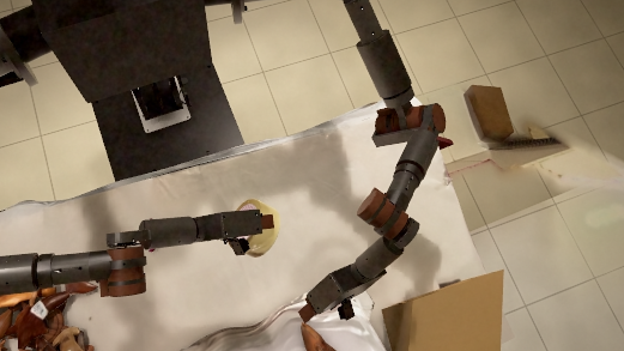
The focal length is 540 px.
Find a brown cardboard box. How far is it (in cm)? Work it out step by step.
Location: (432, 318)
Edge pixels: (391, 350), (501, 311)
Size in pixels = sqrt((501 - 391)**2 + (350 - 311)**2) = 117 px
Real size ~ 24.0 cm
Distance = focal length * real size / size in pixels = 540 * 24.0 / 117 = 110.8 cm
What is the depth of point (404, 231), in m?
0.93
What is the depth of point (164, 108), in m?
1.90
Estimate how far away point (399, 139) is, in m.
1.15
